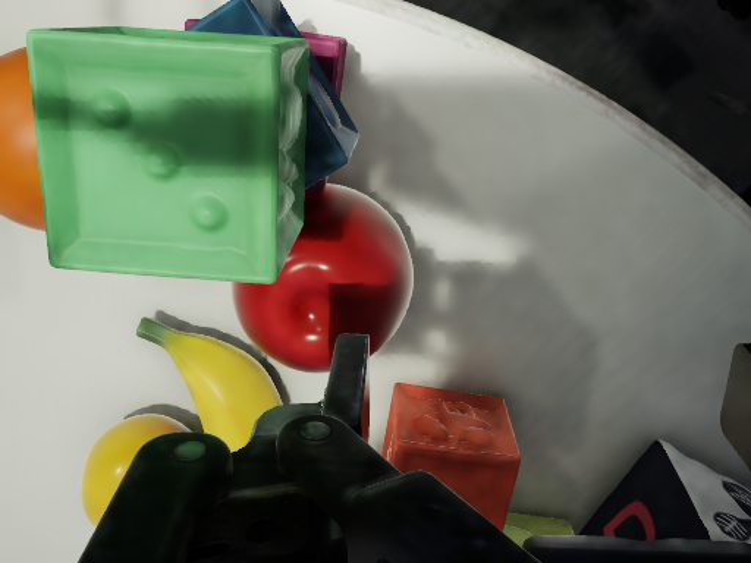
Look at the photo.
1. Give the horizontal offset in the image from the fingertips to the blue cube at (327, 131). A rough figure will do.
For the fingers to line up with the blue cube at (327, 131), the hand should shift 2 in left.
2. distance gripper fingertips→the green cube at (123, 122)? A rough figure will do.
The Euclidean distance from the gripper fingertips to the green cube at (123, 122) is 4 in.
3. Left or right: where is pixel (167, 219) relative to the jaws?
Measured against the claw, pixel (167, 219) lies left.
